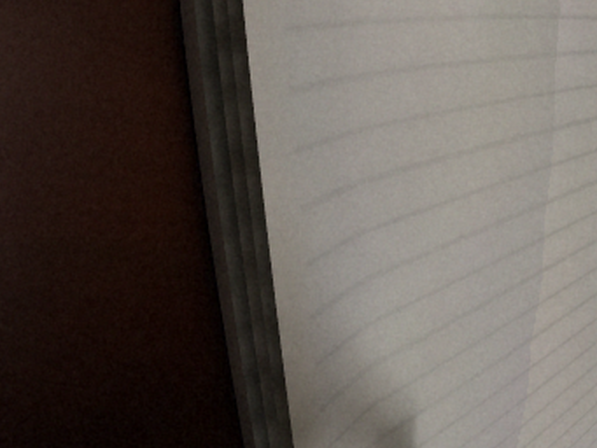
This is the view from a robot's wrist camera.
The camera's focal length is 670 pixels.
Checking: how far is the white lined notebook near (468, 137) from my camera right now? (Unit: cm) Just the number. 11.7
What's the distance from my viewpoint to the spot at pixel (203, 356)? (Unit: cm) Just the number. 10.2
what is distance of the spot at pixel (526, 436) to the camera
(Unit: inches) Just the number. 6.2
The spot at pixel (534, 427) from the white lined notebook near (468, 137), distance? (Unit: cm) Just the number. 8.5
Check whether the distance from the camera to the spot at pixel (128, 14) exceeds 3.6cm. Yes
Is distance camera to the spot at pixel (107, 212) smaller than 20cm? Yes
